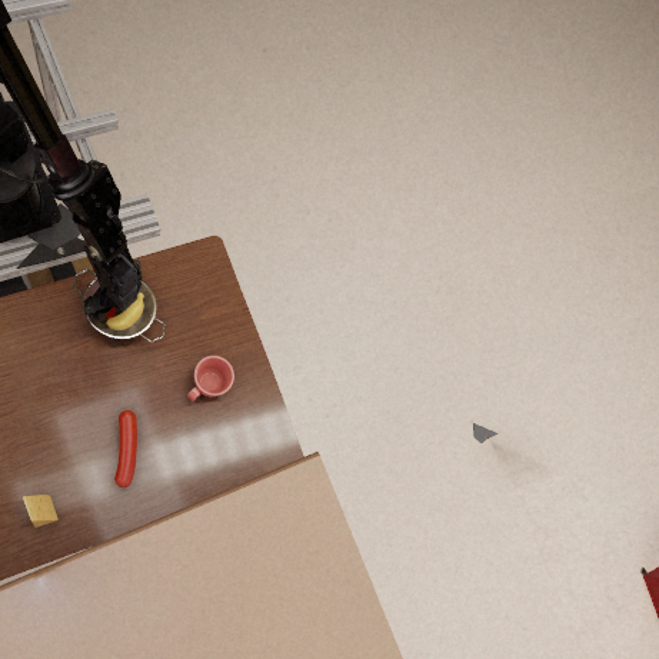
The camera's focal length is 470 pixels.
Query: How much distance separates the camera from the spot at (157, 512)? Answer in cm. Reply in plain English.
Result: The spot at (157, 512) sits about 63.2 cm away.
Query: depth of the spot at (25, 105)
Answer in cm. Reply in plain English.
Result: The camera is 42.9 cm from the spot at (25, 105).
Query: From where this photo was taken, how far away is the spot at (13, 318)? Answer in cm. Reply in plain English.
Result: Maybe 64.7 cm.
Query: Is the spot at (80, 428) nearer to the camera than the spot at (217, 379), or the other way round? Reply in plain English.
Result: Looks like the spot at (80, 428).
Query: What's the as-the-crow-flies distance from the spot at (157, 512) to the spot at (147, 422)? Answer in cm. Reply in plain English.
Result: My estimate is 14.0 cm.
